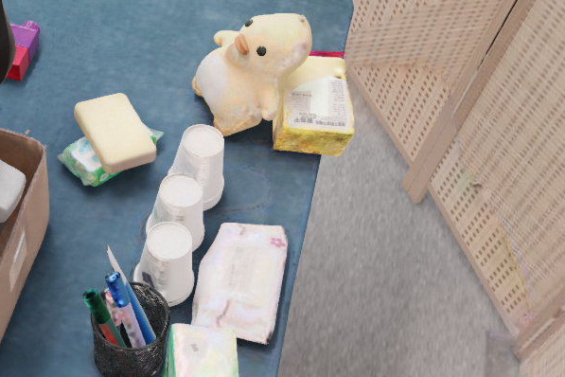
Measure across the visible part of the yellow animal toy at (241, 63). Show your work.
Actual size ≈ 10.8 cm
Edges: (214, 49), (283, 86)
Apparent size = sqrt((283 - 214)^2 + (86 - 49)^2) = 78 px
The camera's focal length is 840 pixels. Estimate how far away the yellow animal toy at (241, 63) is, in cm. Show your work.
Depth = focal length * actual size / apparent size = 840 * 10.8 / 78 = 116.3 cm
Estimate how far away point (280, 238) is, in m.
1.09
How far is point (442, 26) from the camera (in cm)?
187.5
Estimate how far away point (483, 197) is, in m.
1.92
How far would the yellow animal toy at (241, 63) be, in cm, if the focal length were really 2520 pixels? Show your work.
Depth = focal length * actual size / apparent size = 2520 * 10.8 / 78 = 348.9 cm
